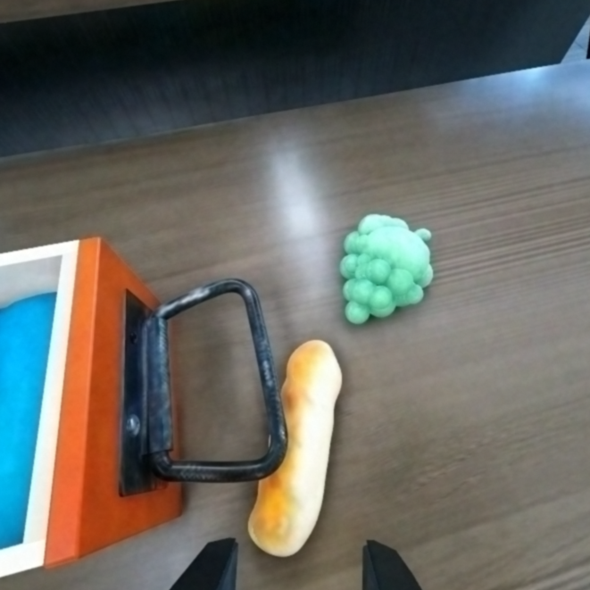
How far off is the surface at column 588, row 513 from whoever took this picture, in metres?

0.163 m

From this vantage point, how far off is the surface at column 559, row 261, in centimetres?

22.9 cm

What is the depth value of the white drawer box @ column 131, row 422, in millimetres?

135 mm

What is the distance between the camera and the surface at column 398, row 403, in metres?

0.191 m

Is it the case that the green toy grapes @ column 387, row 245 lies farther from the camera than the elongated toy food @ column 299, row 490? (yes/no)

yes

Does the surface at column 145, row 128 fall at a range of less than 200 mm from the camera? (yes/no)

no

